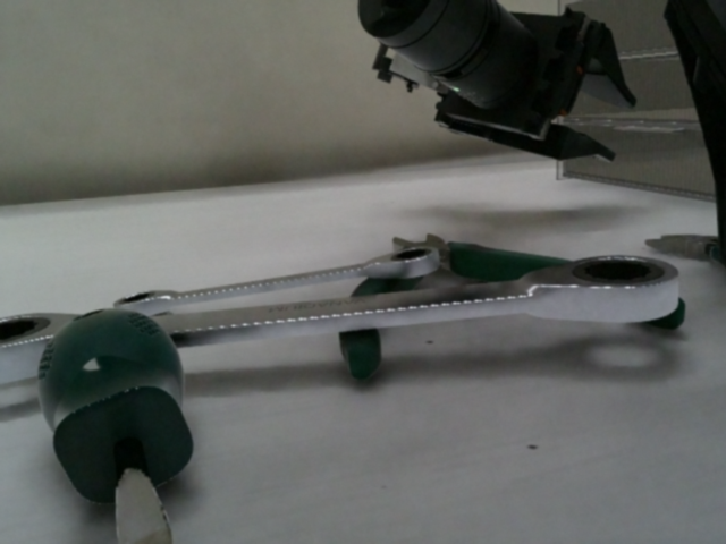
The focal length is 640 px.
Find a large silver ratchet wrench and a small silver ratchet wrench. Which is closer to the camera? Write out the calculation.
Large silver ratchet wrench: pixel (585, 291), depth ≈ 20.0 cm
Small silver ratchet wrench: pixel (410, 260), depth ≈ 25.2 cm
Depths: 20.0 < 25.2
Closer: large silver ratchet wrench
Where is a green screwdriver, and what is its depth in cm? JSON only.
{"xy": [104, 404], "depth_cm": 13.7}
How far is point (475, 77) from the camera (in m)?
0.377
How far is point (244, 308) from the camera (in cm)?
21.4
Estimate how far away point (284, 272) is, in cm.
33.7
